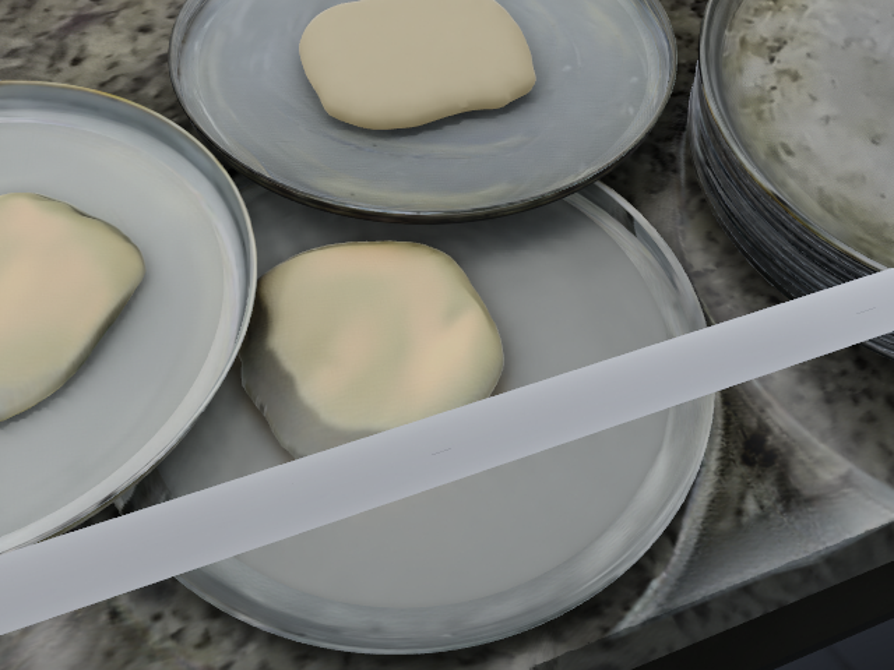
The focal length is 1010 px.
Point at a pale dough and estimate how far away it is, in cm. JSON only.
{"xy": [484, 63], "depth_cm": 66.5}
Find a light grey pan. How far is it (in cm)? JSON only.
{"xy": [148, 370], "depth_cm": 54.7}
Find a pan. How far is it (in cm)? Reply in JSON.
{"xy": [766, 235], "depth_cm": 58.1}
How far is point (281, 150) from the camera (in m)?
0.641
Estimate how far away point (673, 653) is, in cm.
49.4
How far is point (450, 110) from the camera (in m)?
0.654
